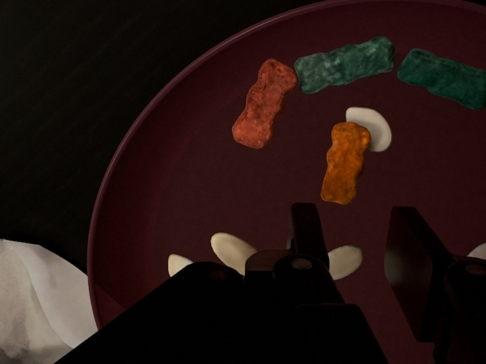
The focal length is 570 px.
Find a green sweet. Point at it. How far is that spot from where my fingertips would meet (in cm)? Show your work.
Where the fingertips would meet: pixel (348, 236), depth ≈ 16.9 cm
Green sweet: pixel (364, 63), depth ≈ 17.4 cm
Forward = object depth − fingertip depth = 17.4 − 16.9 = 0.5 cm
Right of the fingertips ≈ 0.6 cm
Down from the fingertips ≈ -5.2 cm
Total distance = √(forward² + right² + down²) = √(0.5² + 0.6² + (-5.2)²) = 5.3 cm
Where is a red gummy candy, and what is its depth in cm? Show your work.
Pixel: (268, 95)
Edges: (246, 145), (283, 63)
Size in the image = √((283 − 246)² + (145 − 63)²) = 90 px
Actual size ≈ 2.9 cm
Depth = focal length × actual size / size in the image = 570 × 2.9 / 90 = 18.4 cm
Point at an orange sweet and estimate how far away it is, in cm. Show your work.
Pixel: (354, 139)
Edges: (335, 202), (354, 122)
Size in the image = √((354 − 335)² + (202 − 122)²) = 82 px
Actual size ≈ 2.8 cm
Depth = focal length × actual size / size in the image = 570 × 2.8 / 82 = 19.5 cm
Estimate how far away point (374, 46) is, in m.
0.172
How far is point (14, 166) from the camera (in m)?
0.200
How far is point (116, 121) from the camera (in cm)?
19.4
